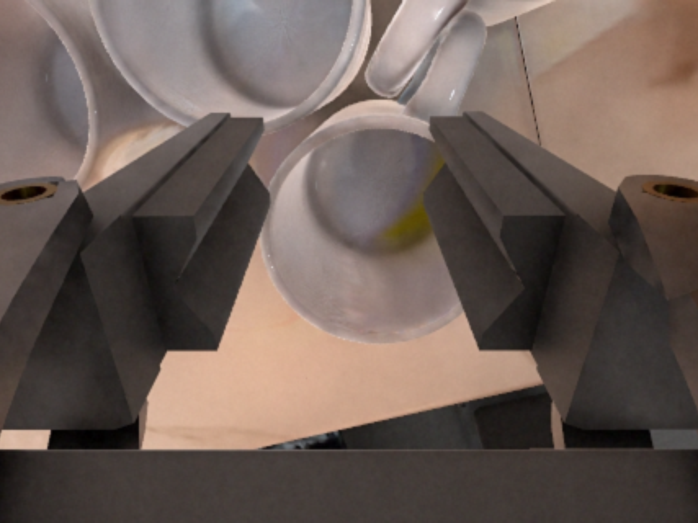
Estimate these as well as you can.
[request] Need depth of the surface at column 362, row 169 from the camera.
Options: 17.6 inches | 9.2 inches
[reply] 9.2 inches
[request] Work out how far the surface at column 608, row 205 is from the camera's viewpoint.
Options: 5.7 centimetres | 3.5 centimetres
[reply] 5.7 centimetres
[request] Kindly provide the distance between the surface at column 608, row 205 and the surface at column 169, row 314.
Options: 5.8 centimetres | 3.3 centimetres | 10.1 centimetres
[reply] 5.8 centimetres
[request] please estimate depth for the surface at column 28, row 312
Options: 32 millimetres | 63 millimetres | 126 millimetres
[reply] 32 millimetres
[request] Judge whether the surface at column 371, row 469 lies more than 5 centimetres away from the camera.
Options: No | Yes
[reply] No
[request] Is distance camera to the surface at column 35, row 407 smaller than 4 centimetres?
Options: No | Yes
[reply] No
